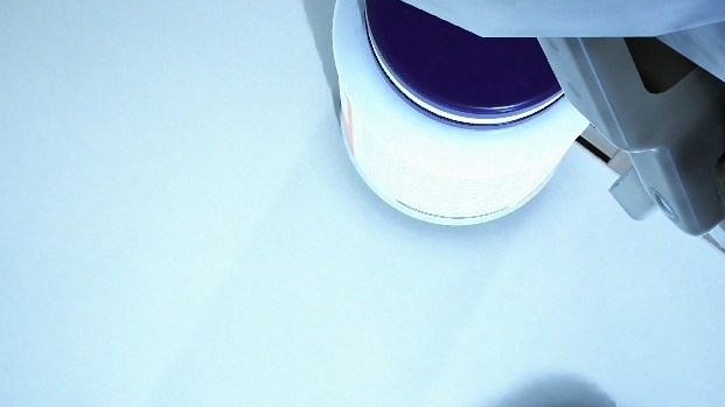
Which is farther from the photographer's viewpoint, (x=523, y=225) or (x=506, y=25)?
(x=523, y=225)

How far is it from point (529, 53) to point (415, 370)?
0.117m

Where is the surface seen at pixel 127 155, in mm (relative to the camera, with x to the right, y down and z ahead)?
(-51, -10, 380)

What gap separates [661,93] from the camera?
0.624ft

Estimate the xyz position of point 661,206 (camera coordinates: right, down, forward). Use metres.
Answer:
(0.037, 0.000, 0.215)

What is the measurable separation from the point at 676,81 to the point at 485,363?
0.619ft

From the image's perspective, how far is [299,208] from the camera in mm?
378

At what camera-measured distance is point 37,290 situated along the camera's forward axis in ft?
1.235

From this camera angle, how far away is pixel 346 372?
373 millimetres

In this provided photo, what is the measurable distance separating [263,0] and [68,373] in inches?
3.60

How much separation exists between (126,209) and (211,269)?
0.075 feet

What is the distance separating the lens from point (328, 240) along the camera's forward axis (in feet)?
1.236

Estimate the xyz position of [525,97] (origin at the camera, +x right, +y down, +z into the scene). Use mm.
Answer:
(25, -17, 272)

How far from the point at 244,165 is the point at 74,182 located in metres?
0.037

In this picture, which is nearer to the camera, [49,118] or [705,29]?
[705,29]

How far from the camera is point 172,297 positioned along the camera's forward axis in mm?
376

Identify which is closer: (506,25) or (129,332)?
(506,25)

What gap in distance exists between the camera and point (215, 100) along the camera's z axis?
14.99 inches

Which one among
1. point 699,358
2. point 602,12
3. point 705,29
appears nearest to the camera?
point 602,12

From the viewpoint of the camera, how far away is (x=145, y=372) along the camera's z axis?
1.227 feet

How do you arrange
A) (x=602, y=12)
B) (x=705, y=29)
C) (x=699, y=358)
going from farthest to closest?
(x=699, y=358)
(x=705, y=29)
(x=602, y=12)

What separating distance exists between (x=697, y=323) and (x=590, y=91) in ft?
0.646

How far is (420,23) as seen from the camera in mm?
274
